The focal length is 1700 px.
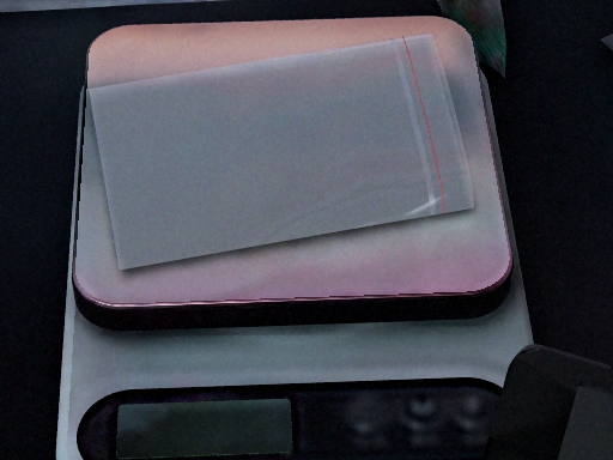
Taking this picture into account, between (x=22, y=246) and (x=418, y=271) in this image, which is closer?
(x=418, y=271)

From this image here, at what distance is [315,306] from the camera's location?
48.0cm

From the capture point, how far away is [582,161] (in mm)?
562

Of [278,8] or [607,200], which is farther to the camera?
[278,8]

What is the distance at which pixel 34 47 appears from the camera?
601 mm

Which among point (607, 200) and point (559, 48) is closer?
point (607, 200)

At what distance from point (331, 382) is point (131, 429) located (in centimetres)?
5.7

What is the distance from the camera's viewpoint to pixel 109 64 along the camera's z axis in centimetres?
54.7

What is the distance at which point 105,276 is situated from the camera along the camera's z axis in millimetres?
485

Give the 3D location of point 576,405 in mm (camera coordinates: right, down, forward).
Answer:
(52, 34, 330)

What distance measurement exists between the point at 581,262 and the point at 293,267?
0.100m

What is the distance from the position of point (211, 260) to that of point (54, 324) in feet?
0.191

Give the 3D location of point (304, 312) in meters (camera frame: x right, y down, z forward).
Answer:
(-0.001, 0.023, 0.481)

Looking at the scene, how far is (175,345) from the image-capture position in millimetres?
487

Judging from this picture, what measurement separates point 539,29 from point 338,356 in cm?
18.0

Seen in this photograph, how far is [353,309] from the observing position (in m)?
0.482

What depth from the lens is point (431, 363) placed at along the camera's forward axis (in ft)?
1.583
